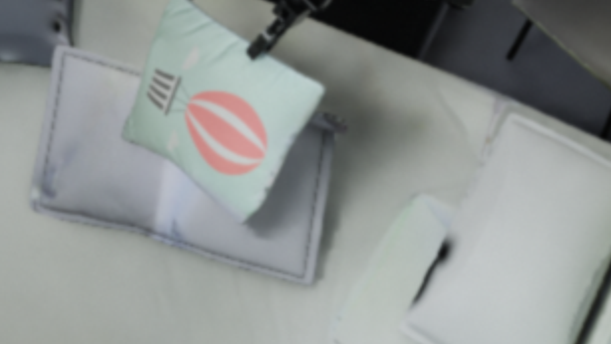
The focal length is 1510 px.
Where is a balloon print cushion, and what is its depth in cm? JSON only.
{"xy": [211, 84], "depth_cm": 340.4}
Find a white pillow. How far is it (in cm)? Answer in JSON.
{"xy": [526, 217], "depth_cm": 367.9}
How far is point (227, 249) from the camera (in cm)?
378.4
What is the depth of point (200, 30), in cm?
338.7
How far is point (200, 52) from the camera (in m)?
3.395
